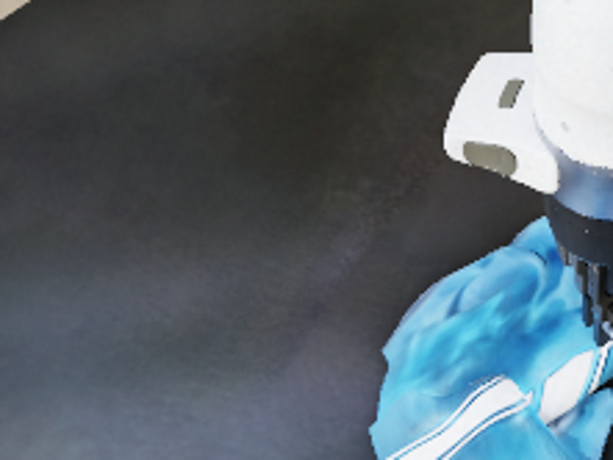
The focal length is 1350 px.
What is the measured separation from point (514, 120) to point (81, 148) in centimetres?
43.2

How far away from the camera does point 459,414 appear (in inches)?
33.25

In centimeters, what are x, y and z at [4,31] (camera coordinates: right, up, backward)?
(-23.4, 15.5, -108.0)

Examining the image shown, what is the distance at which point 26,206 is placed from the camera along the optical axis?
1.009 metres

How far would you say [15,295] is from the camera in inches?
38.60

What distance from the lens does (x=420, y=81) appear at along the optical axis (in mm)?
989

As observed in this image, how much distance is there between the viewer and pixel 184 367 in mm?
932

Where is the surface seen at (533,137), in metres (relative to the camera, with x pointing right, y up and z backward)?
(0.114, 0.046, -0.671)

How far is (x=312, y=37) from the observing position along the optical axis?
3.357ft

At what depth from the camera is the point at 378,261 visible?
0.935 metres

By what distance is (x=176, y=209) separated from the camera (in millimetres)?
984

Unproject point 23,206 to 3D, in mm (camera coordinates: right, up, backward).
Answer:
(-202, 18, -1010)

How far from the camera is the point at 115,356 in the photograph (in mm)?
946
